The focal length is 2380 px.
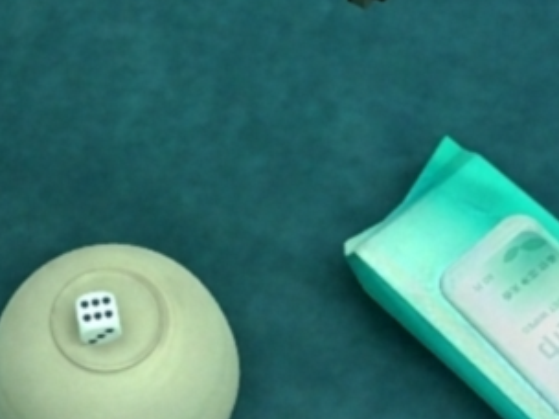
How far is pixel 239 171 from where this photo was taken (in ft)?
3.743

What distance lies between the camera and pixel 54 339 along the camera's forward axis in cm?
103.7

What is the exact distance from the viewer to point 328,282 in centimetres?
111.3

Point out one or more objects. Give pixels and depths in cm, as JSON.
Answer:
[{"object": "white die", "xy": [94, 322], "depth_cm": 102.0}, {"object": "upturned bowl", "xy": [37, 381], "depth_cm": 103.7}]

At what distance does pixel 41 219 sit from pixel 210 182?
3.26 inches

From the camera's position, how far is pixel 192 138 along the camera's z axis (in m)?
1.149

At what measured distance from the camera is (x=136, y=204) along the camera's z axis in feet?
3.713

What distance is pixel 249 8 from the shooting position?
1185 millimetres

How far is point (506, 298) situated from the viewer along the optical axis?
1059 millimetres

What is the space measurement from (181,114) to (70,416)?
0.188 metres

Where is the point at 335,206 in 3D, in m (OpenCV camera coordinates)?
(0.027, -0.001, 1.132)

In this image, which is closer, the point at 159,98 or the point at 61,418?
the point at 61,418

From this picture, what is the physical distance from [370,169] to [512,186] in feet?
0.268

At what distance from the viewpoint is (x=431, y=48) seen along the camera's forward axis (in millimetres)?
1175

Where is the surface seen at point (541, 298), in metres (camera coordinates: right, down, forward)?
(0.115, 0.039, 1.059)

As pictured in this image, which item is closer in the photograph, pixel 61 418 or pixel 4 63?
pixel 61 418

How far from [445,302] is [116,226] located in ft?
0.549
